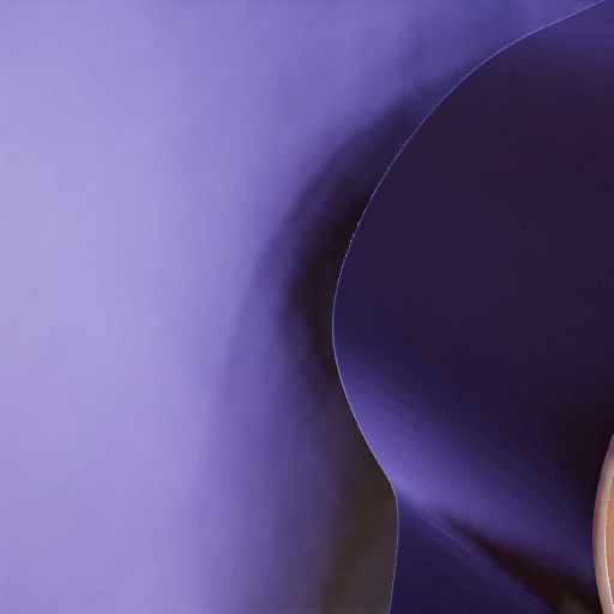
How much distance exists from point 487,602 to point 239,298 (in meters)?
0.129

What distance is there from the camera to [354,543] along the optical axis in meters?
0.444

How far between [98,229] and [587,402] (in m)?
0.136

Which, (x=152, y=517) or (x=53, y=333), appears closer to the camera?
(x=53, y=333)

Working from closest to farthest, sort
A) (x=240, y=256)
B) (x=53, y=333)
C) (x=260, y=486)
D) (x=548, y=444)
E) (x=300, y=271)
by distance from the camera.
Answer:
(x=548, y=444), (x=53, y=333), (x=240, y=256), (x=300, y=271), (x=260, y=486)

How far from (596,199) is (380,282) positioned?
0.063 meters

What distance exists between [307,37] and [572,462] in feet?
0.468

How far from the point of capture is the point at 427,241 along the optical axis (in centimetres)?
26.6

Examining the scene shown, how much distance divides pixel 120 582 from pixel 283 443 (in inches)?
3.01

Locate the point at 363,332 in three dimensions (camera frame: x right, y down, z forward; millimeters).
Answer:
(16, 7, 282)

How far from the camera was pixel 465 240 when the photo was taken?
25.8cm

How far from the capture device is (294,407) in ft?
1.212

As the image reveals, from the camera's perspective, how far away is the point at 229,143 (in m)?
0.291

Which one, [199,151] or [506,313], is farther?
[199,151]

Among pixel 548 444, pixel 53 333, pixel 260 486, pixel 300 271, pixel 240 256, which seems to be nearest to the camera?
pixel 548 444

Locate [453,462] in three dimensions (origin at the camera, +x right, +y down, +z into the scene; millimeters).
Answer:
(40, 43, 276)

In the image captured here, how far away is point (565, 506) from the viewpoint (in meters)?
0.241

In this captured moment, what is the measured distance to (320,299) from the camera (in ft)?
1.151

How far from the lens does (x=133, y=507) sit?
33.7 centimetres

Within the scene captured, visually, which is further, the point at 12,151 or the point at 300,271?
the point at 300,271

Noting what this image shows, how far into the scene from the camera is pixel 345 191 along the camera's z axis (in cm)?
33.3

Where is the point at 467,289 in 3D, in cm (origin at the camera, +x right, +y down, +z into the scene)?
(4.1, -0.4, 25.4)

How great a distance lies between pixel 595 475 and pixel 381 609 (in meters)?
0.286
